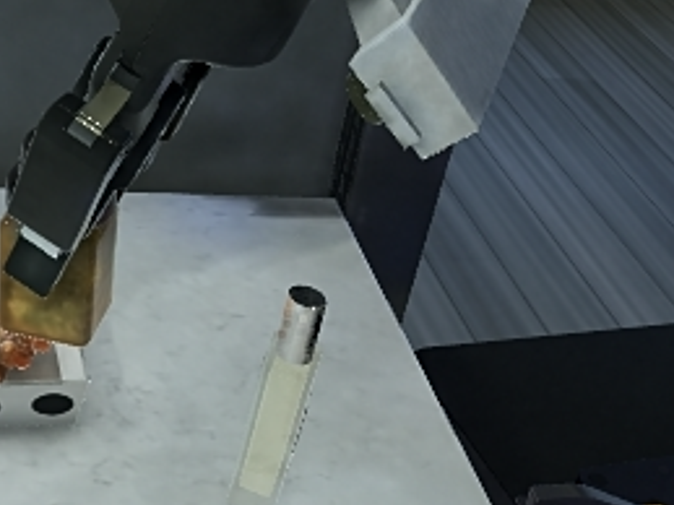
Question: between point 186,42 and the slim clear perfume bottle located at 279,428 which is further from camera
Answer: the slim clear perfume bottle located at 279,428

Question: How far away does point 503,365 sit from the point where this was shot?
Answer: 908mm

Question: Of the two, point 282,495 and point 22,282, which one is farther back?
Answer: point 282,495

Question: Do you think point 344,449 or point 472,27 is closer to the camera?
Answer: point 472,27

